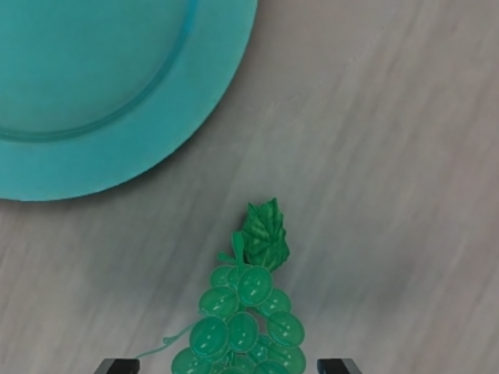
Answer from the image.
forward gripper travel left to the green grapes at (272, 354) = 20 mm
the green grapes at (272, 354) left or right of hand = right
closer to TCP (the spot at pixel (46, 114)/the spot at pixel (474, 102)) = the spot at pixel (46, 114)
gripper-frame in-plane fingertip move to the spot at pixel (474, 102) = 139 mm to the right, 129 mm up
